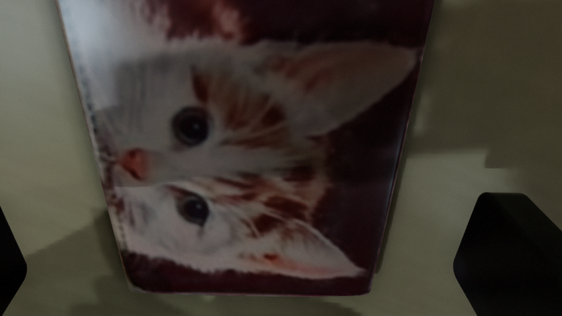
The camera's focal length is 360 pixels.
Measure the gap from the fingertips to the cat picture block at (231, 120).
0.015 m.
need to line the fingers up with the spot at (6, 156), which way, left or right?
Left.
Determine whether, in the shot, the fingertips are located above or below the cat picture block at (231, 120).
Below.
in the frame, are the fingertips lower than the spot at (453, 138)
Yes.
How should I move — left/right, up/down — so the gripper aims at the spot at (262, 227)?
Right 0.005 m; down 0.020 m.
